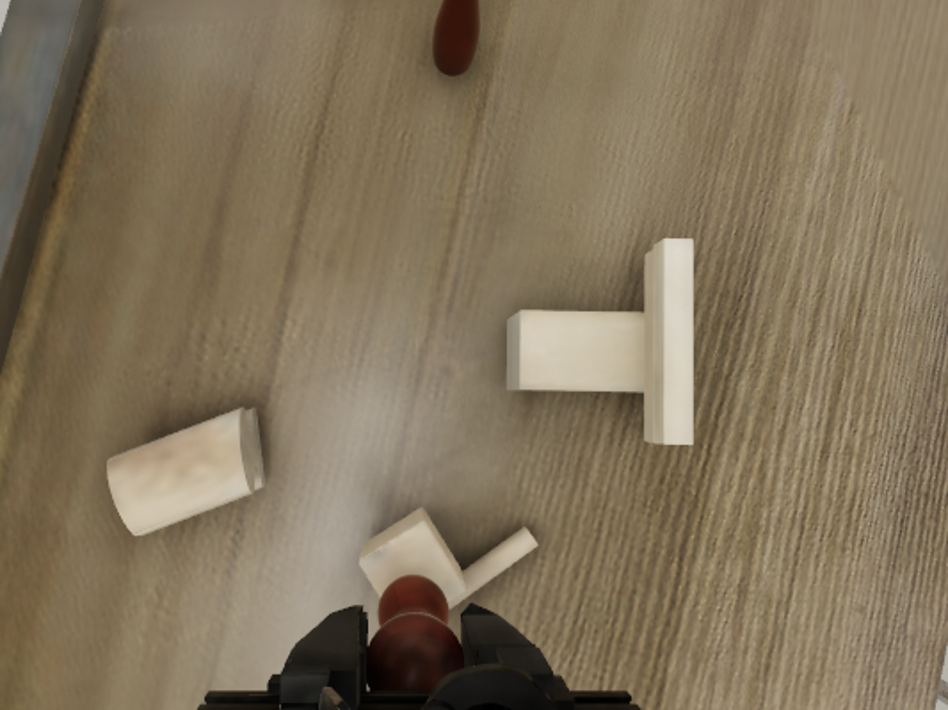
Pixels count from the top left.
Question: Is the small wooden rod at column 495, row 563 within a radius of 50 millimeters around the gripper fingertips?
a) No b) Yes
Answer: a) No

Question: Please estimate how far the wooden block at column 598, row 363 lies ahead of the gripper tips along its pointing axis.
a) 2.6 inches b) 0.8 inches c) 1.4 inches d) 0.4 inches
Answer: c) 1.4 inches

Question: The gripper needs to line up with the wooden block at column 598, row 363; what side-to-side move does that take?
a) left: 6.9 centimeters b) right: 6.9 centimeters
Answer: b) right: 6.9 centimeters

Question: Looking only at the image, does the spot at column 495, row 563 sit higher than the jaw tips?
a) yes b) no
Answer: a) yes

